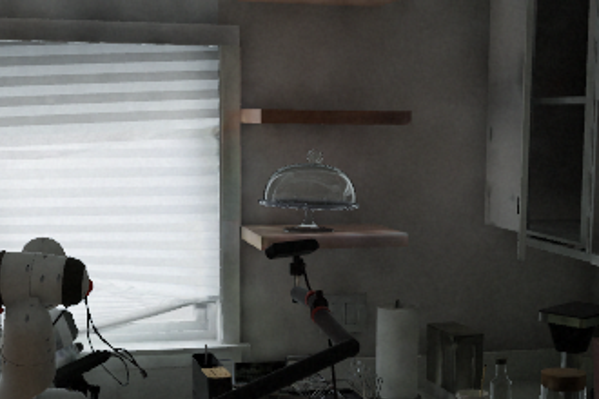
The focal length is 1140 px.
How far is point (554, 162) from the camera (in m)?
3.701
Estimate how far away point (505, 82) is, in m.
3.468
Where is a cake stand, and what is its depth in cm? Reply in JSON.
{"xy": [307, 209], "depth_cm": 328.4}
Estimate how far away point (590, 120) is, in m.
2.957
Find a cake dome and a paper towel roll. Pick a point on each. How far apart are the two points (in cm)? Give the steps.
Cake dome: at (338, 187), depth ≈ 319.2 cm
Paper towel roll: at (396, 343), depth ≈ 340.8 cm
Offset across the image ≈ 47.9 cm
Depth offset = 340.8 − 319.2 = 21.6 cm
Straight-line distance = √(offset across the image² + depth offset²) = √(47.9² + 21.6²) = 52.5 cm
